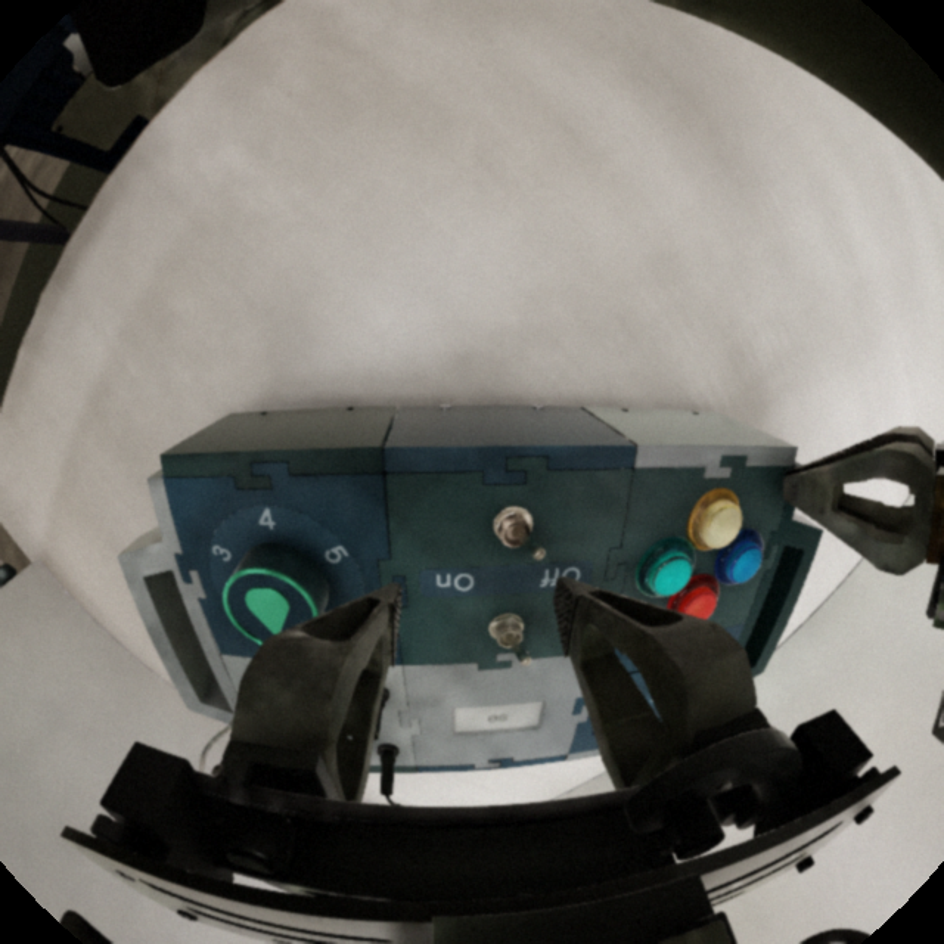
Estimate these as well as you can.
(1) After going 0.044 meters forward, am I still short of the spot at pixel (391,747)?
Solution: no
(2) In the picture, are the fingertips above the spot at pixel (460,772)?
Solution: yes
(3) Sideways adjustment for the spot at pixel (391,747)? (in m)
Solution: left by 0.049 meters
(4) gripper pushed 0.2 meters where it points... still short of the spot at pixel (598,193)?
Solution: no
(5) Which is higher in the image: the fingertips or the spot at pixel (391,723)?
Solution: the fingertips
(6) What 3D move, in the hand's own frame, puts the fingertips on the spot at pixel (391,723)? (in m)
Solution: left by 0.047 meters, then down by 0.112 meters, then forward by 0.029 meters
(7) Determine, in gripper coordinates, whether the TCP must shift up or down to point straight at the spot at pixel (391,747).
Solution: down
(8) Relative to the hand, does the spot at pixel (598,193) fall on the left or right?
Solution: right
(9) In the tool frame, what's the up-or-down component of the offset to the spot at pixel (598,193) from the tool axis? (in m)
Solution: up by 0.178 meters
